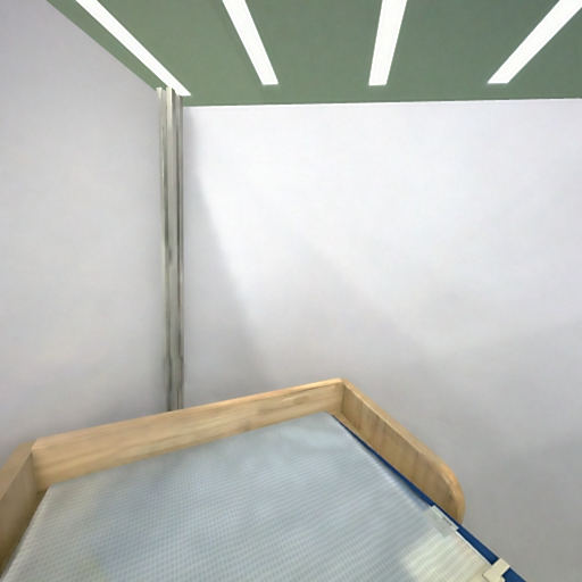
depth reading for the point at (210, 136): 44.0 centimetres.
depth at the point at (422, 430): 45.3 centimetres.
estimated depth of the blue binder near (493, 558): 19.6 centimetres.
more distant: the point at (521, 440) or the point at (30, 538): The point at (521, 440).
Euclidean the blue binder near (493, 558)–the point at (210, 136): 62.7 centimetres.
the point at (246, 404) compared to the point at (129, 426), nearer: The point at (129, 426).
range to the point at (424, 515): 22.4 centimetres.
